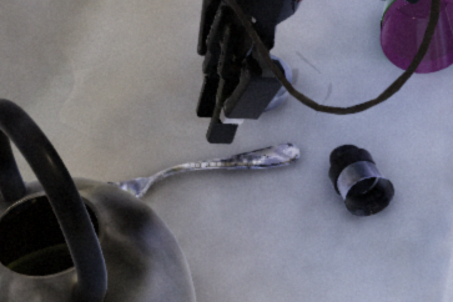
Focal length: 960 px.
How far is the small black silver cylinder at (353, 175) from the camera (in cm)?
79.8
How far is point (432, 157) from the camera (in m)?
0.81
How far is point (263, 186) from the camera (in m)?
0.82
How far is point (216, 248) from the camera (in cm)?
77.7
